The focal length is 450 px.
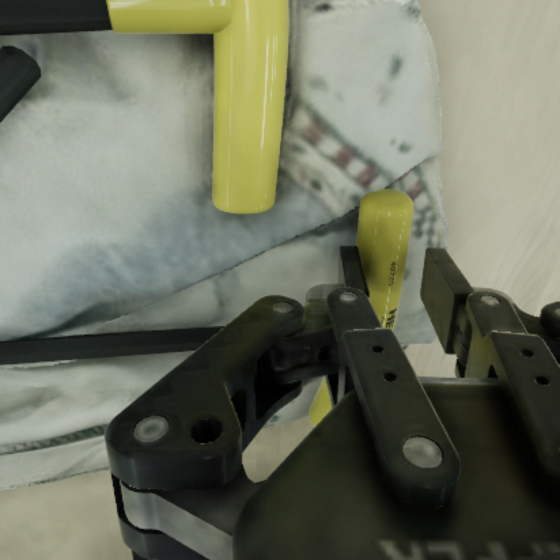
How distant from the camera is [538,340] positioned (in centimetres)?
9.9

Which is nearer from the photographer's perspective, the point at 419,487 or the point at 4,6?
the point at 419,487

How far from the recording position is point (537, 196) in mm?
227

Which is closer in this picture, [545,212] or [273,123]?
[273,123]

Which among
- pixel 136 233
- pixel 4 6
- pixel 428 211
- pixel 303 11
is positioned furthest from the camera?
pixel 428 211

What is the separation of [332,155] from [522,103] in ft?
0.35

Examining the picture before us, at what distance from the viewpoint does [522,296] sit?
273 millimetres

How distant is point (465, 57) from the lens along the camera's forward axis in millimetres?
170

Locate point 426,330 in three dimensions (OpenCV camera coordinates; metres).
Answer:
(0.073, 0.024, 0.221)

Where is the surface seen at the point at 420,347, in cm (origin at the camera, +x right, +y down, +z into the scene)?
(8.6, 3.9, 27.2)

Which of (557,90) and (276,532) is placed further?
(557,90)

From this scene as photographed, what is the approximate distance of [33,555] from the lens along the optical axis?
279 mm

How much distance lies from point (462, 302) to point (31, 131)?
0.471ft

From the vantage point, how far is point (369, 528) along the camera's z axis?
7.0 centimetres

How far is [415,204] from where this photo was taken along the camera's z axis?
0.18m

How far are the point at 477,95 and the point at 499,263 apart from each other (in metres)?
0.10

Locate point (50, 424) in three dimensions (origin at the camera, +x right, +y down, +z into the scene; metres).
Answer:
(-0.097, 0.060, 0.207)

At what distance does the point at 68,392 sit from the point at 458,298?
15.8 cm

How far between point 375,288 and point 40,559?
0.834 ft

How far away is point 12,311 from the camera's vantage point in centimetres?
16.1

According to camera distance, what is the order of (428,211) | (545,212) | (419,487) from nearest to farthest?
(419,487), (428,211), (545,212)

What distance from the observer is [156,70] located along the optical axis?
13.8 cm

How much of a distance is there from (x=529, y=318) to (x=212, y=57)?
0.12 m
